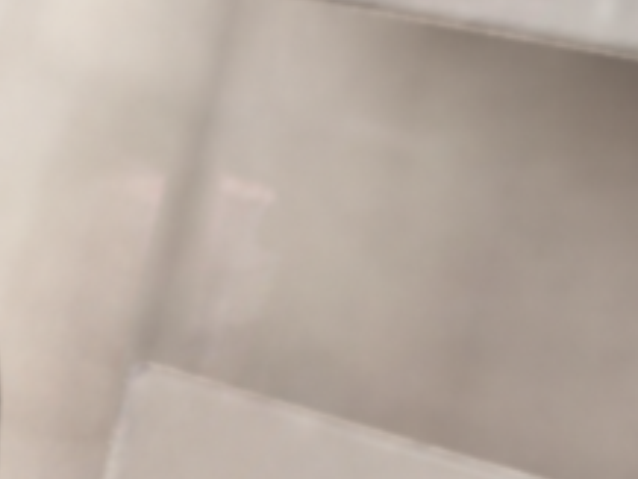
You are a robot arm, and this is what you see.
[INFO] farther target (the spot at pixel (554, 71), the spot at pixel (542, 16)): the spot at pixel (554, 71)
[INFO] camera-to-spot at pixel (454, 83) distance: 27.2cm
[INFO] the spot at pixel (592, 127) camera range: 25.8cm
